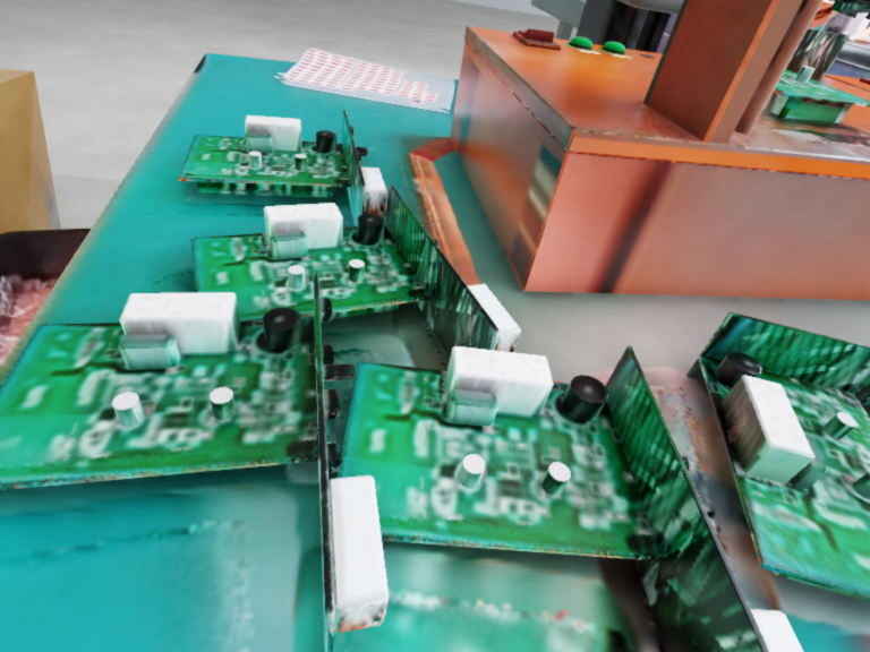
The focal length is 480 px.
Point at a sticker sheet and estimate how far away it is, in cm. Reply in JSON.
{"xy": [357, 71], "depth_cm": 47.1}
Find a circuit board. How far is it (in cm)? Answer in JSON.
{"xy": [446, 483], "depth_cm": 12.7}
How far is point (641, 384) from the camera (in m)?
0.139
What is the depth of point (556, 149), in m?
0.190
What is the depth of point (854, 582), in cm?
12.3
